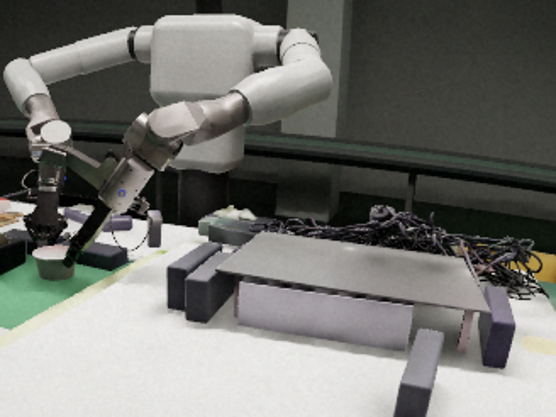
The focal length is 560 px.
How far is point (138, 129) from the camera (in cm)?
85.7
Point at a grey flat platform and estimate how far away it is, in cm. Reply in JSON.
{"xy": [283, 287], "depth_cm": 71.0}
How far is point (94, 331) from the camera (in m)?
0.699
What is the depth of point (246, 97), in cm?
92.3
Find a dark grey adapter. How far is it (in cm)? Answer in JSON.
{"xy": [422, 351], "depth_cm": 54.6}
